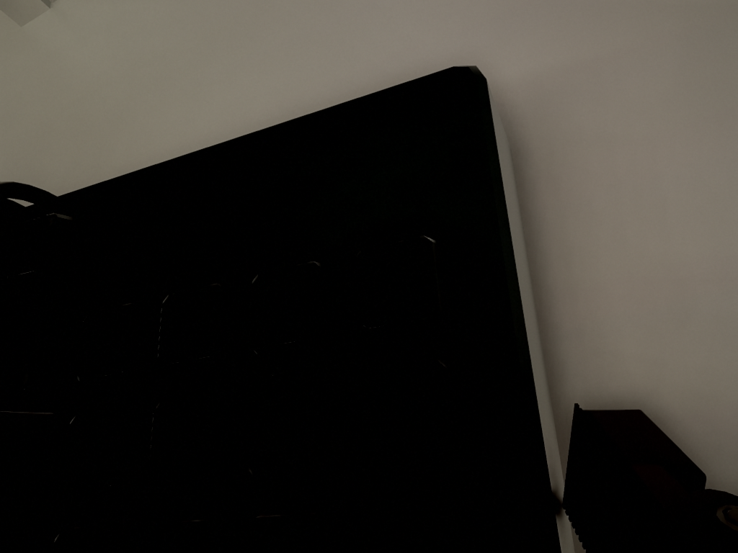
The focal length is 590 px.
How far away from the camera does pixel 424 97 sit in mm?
108

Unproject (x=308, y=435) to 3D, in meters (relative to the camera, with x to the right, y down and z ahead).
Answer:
(-0.009, 0.023, 0.086)

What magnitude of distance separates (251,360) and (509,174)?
58 mm

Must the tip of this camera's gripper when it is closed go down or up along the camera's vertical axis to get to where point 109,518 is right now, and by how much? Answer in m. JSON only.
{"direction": "down", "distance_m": 0.018}

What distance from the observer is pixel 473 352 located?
89mm

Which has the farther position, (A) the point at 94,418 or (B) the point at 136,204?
(B) the point at 136,204

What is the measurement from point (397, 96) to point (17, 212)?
101 mm

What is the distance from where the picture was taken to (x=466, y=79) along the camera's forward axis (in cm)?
10.5

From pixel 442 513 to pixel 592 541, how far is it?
0.020m

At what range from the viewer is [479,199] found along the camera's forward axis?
97 millimetres

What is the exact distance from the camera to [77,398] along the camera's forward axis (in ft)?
0.388

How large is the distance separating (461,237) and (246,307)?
4.0 cm

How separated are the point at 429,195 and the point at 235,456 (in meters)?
0.054

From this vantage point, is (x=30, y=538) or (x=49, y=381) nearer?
(x=30, y=538)

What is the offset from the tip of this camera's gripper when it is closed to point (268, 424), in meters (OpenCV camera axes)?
(-0.008, -0.003, 0.002)

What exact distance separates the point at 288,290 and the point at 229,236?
0.086 ft

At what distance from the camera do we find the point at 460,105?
0.341 ft

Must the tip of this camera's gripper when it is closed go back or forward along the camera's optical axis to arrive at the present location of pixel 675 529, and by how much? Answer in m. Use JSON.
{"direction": "back", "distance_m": 0.030}

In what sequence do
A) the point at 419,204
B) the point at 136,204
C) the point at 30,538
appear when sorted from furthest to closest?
the point at 136,204, the point at 419,204, the point at 30,538

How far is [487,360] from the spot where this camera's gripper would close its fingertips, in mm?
28

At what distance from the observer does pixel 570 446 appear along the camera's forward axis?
84 millimetres

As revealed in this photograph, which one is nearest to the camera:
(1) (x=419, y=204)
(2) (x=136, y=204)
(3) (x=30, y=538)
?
(3) (x=30, y=538)

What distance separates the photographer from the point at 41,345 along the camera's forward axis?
0.383ft

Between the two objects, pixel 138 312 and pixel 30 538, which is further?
pixel 138 312

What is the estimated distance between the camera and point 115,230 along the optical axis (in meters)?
0.130

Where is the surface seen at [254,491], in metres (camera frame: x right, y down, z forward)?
(-0.019, 0.035, 0.096)

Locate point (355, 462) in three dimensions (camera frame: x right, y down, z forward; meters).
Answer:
(-0.002, 0.028, 0.090)
